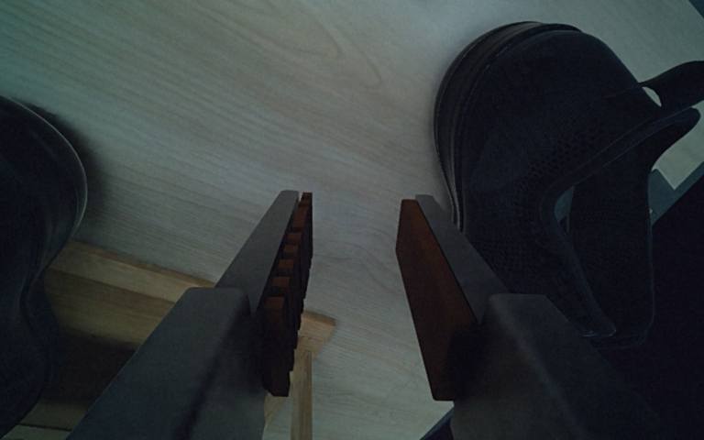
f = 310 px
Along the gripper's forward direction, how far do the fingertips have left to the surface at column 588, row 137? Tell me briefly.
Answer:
Estimated 4cm.
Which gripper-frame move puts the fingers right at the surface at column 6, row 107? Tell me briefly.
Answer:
16cm left, 1cm up and 9cm forward, gripper frame.
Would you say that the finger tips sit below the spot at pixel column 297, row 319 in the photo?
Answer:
No.
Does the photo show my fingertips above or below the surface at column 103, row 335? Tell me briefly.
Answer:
In the photo, the fingertips are above the surface at column 103, row 335.
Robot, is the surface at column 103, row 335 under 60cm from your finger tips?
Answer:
Yes.
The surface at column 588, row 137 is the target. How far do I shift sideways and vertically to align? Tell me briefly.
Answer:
Roughly 8cm right and 1cm up.
